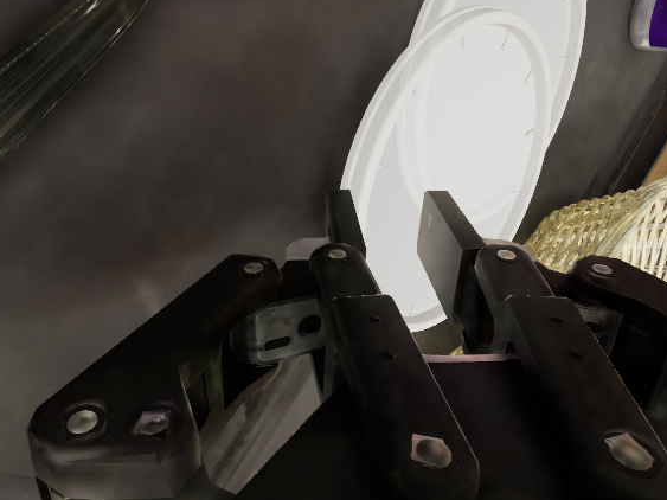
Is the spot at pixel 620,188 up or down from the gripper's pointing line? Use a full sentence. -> For pointing at the spot at pixel 620,188, the required vertical shift in the gripper's own frame is down.
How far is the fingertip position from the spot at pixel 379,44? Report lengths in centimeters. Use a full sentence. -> Right now, the spot at pixel 379,44 is 5.3 centimeters from the gripper tips.
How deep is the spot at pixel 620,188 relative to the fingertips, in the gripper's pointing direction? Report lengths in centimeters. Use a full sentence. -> To be level with the spot at pixel 620,188, the gripper must still advance 19.4 centimeters.
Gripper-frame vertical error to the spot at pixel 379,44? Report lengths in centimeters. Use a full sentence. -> The gripper's vertical error to the spot at pixel 379,44, expressed in its own frame, is 4.7 centimeters up.
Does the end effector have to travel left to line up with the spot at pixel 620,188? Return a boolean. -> false
